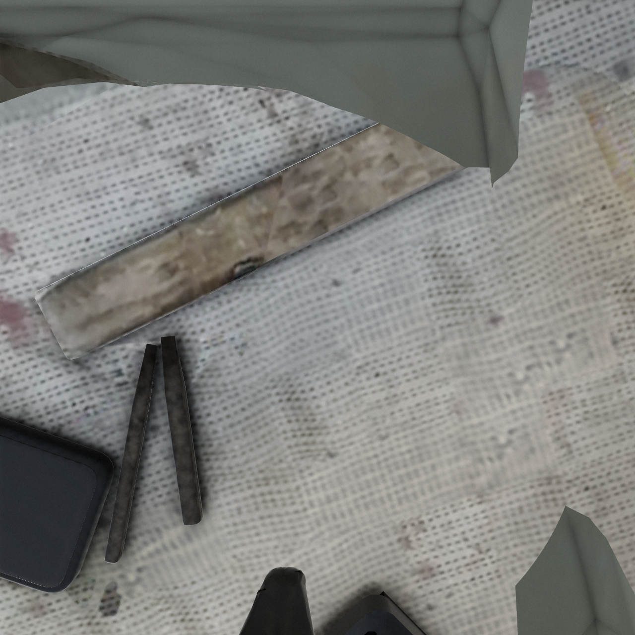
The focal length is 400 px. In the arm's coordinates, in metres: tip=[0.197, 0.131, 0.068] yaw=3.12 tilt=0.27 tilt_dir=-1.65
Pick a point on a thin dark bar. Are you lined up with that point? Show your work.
Thin dark bar: at (173, 378)
Where the gripper would land: (299, 429)
Error right in the image ≈ -0.061 m
Error up in the image ≈ 0.029 m
Image right, in the arm's axes = (cos(yaw), sin(yaw)) = (cos(3.12), sin(3.12)) = (-1.000, 0.022)
Image up, in the arm's axes = (-sin(yaw), cos(yaw)) = (-0.022, -1.000)
Move = error right * image right + error up * image up = -0.061 * (-1.000, 0.022) + 0.029 * (-0.022, -1.000) = (0.060, -0.030) m
Target = tip + move = (0.197, 0.131) + (0.060, -0.030) = (0.257, 0.101) m
Distance to move = sqrt(0.060^2 + (-0.030)^2) = 0.067 m
Lined up (within 0.02 m)? 0.067 >= 0.02, so no
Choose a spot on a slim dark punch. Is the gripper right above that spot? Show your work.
Slim dark punch: at (130, 480)
Where the gripper would land: (299, 429)
Error right in the image ≈ -0.084 m
Error up in the image ≈ -0.023 m
Image right, in the arm's axes = (cos(yaw), sin(yaw)) = (cos(3.12), sin(3.12)) = (-1.000, 0.022)
Image up, in the arm's axes = (-sin(yaw), cos(yaw)) = (-0.022, -1.000)
Move = error right * image right + error up * image up = -0.084 * (-1.000, 0.022) + (-0.023) * (-0.022, -1.000) = (0.085, 0.021) m
Target = tip + move = (0.197, 0.131) + (0.085, 0.021) = (0.282, 0.152) m
Distance to move = sqrt(0.085^2 + 0.021^2) = 0.088 m
Lined up (within 0.02 m)? 0.088 >= 0.02, so no
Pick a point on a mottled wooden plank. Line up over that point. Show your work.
Mottled wooden plank: at (263, 232)
Where the gripper would land: (299, 429)
Error right in the image ≈ -0.016 m
Error up in the image ≈ 0.099 m
Image right, in the arm's axes = (cos(yaw), sin(yaw)) = (cos(3.12), sin(3.12)) = (-1.000, 0.022)
Image up, in the arm's axes = (-sin(yaw), cos(yaw)) = (-0.022, -1.000)
Move = error right * image right + error up * image up = -0.016 * (-1.000, 0.022) + 0.099 * (-0.022, -1.000) = (0.014, -0.099) m
Target = tip + move = (0.197, 0.131) + (0.014, -0.099) = (0.211, 0.032) m
Distance to move = sqrt(0.014^2 + (-0.099)^2) = 0.100 m
Lined up already (within 0.02 m)? 0.100 >= 0.02, so no
